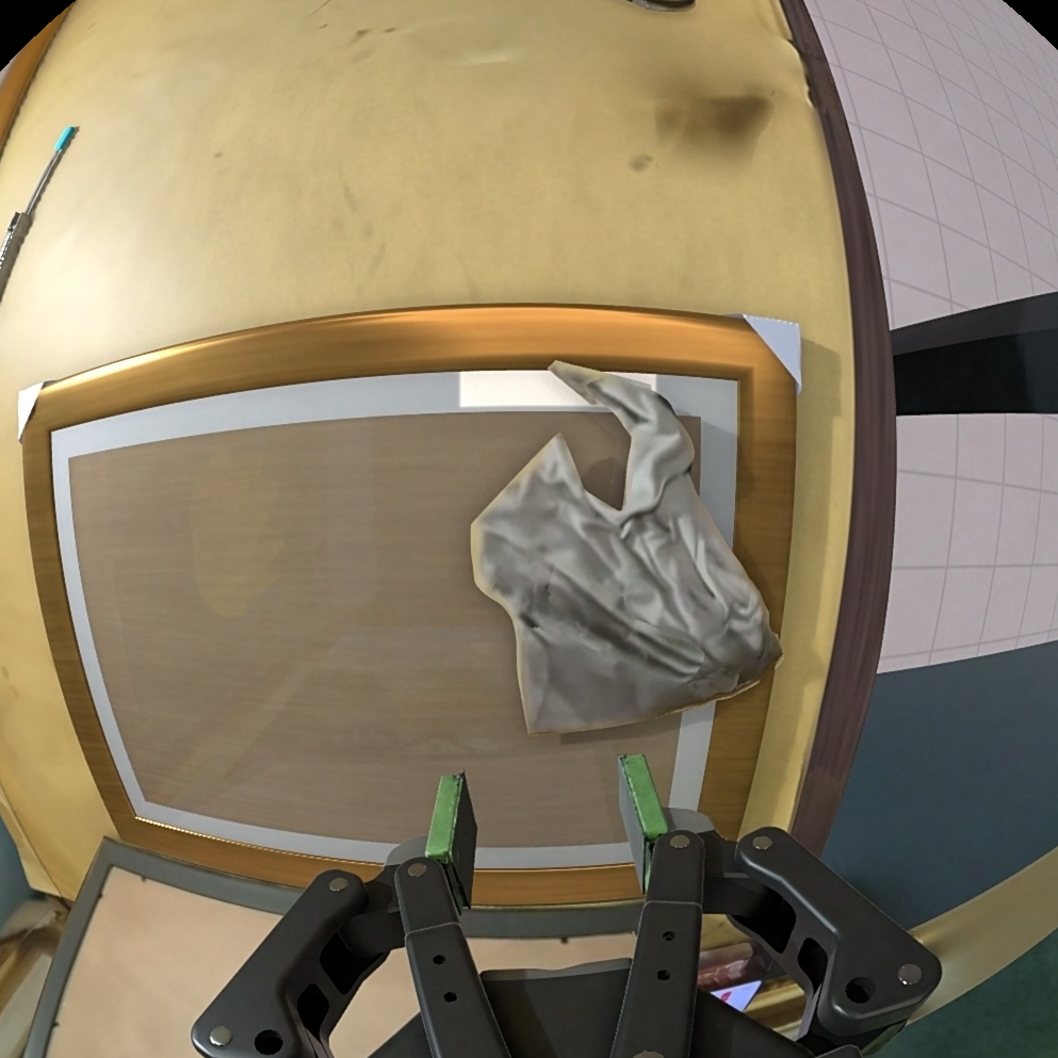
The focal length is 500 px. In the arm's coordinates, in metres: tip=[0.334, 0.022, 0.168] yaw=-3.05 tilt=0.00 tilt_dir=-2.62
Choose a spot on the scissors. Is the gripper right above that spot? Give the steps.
Scissors: at (654, 5)
Where the gripper would land: (535, 673)
Offset right in the image: about 0.110 m
Offset up in the image: about 0.393 m
Image right, in the arm's axes = (cos(yaw), sin(yaw)) = (cos(-3.05), sin(-3.05)) = (-0.996, -0.091)
Image up, in the arm's axes = (-sin(yaw), cos(yaw)) = (0.091, -0.996)
Move = offset right * image right + offset up * image up = 0.110 * (-0.996, -0.091) + 0.393 * (0.091, -0.996) = (-0.074, -0.401) m
Goal = tip + move = (0.334, 0.022) + (-0.074, -0.401) = (0.260, -0.379) m
Distance to move = sqrt((-0.074)^2 + (-0.401)^2) = 0.408 m
Lined up (within 0.02 m)? 0.408 >= 0.02, so no
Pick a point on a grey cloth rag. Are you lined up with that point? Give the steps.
Grey cloth rag: at (608, 632)
Where the gripper would land: (535, 673)
Offset right in the image: about 0.035 m
Offset up in the image: about 0.019 m
Image right, in the arm's axes = (cos(yaw), sin(yaw)) = (cos(-3.05), sin(-3.05)) = (-0.996, -0.091)
Image up, in the arm's axes = (-sin(yaw), cos(yaw)) = (0.091, -0.996)
Move = offset right * image right + offset up * image up = 0.035 * (-0.996, -0.091) + 0.019 * (0.091, -0.996) = (-0.033, -0.022) m
Goal = tip + move = (0.334, 0.022) + (-0.033, -0.022) = (0.301, 0.000) m
Distance to move = sqrt((-0.033)^2 + (-0.022)^2) = 0.040 m
Lined up (within 0.02 m)? 0.040 >= 0.02, so no
